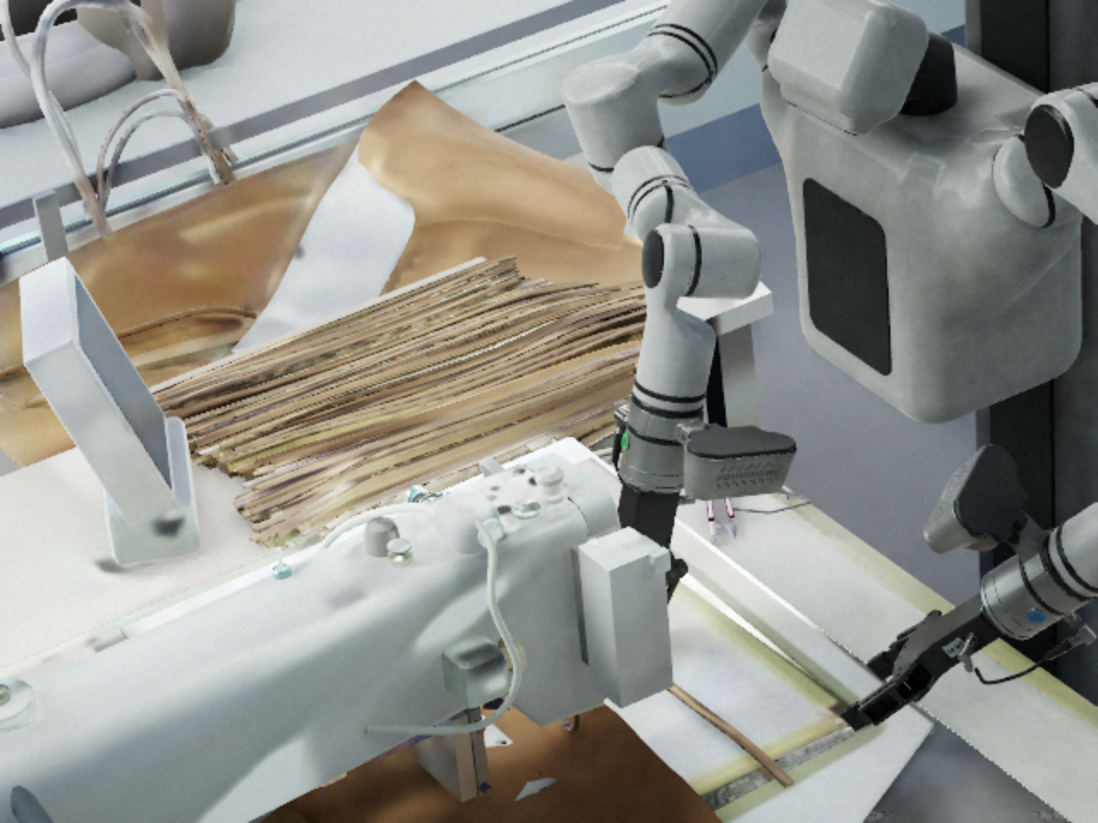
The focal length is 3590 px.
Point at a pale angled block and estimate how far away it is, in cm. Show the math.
Pixel: (69, 330)
Opposite edges: (45, 265), (178, 555)
Span in pixels = √((178 − 45)² + (555 − 265)²) = 319 px
Physical span ≈ 27.8 cm
Depth = focal length × physical span ÷ span in pixels = 3590 × 27.8 ÷ 319 = 312.9 cm
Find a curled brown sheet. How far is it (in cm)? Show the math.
Pixel: (460, 150)
Opposite edges: (365, 126), (590, 243)
Span in pixels = √((590 − 365)² + (243 − 126)²) = 254 px
Physical span ≈ 26.5 cm
Depth = focal length × physical span ÷ span in pixels = 3590 × 26.5 ÷ 254 = 374.5 cm
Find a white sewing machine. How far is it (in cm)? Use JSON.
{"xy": [263, 726], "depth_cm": 253.8}
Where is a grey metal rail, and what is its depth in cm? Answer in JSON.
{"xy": [429, 57], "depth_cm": 376.1}
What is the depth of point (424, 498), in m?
2.69
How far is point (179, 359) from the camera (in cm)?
357.7
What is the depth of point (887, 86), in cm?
287.2
